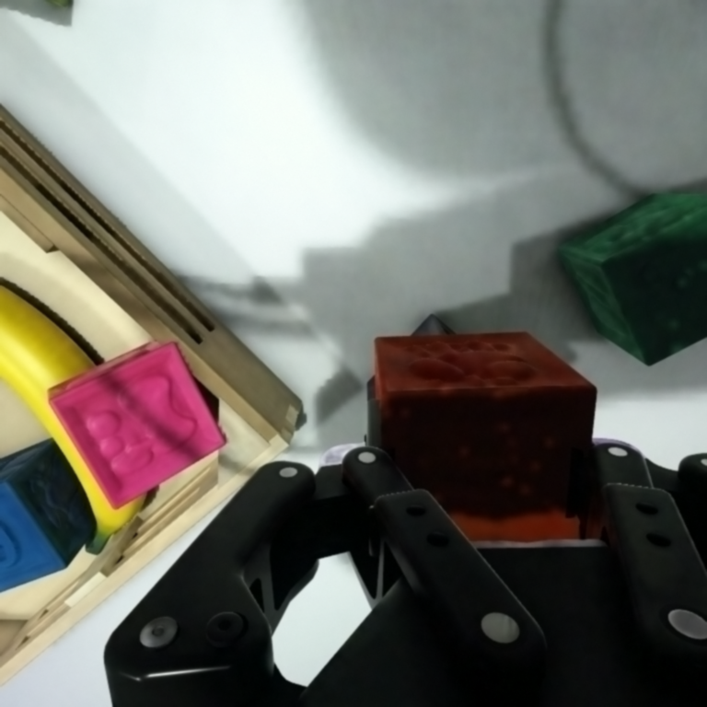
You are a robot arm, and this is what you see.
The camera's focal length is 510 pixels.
> Which is nearest the camera out of point (98, 337) and the green block at (653, 282)?
green block at (653, 282)
> Guess how far point (645, 314) is from the lens. In centimeters, please. Number only.
22.1
> Which has the larger distance to the camera, point (147, 197) or the pink block at (132, 421)?
point (147, 197)
> For this image, determine the depth of point (652, 432). In centimeters, please. Number only.
29.6
> What's the distance to point (147, 461) from the camera position? In centimeters, please. Number only.
22.2
